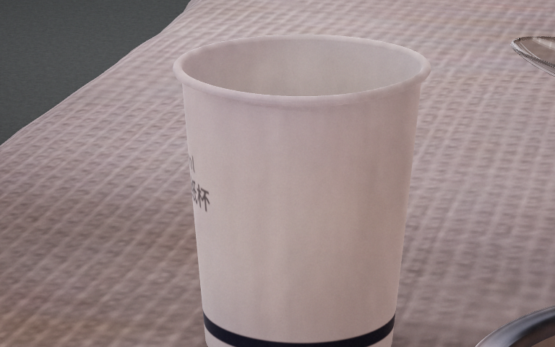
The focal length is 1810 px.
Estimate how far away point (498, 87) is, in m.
0.84
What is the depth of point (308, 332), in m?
0.52
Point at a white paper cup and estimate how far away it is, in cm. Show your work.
Pixel: (284, 208)
Edge pixels: (191, 190), (408, 190)
Size in pixels = 408 - 191 = 217 px
Physical size ≈ 6.2 cm
Distance from the camera = focal length · physical size / size in pixels = 1810 · 6.2 / 217 = 51.7 cm
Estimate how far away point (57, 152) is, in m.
0.73
